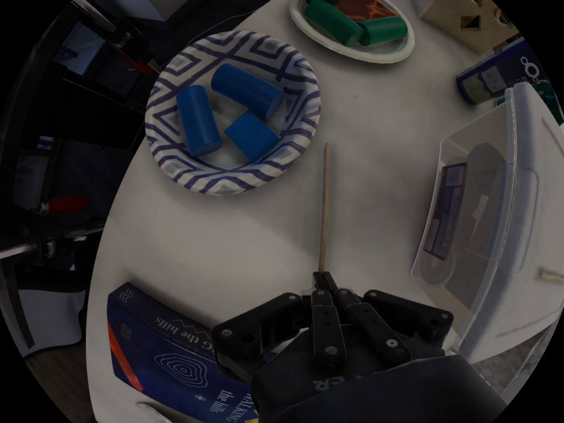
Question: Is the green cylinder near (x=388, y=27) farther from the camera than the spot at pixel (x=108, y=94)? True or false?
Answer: false

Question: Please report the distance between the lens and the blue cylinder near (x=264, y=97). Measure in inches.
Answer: about 5.6in

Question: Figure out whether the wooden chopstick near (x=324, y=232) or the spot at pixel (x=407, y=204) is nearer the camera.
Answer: the wooden chopstick near (x=324, y=232)

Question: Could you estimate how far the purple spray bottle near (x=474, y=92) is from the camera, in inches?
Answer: about 5.5in

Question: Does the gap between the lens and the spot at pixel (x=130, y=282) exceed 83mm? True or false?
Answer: true

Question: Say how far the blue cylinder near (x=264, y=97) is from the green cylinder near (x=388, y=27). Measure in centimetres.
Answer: about 16.3cm

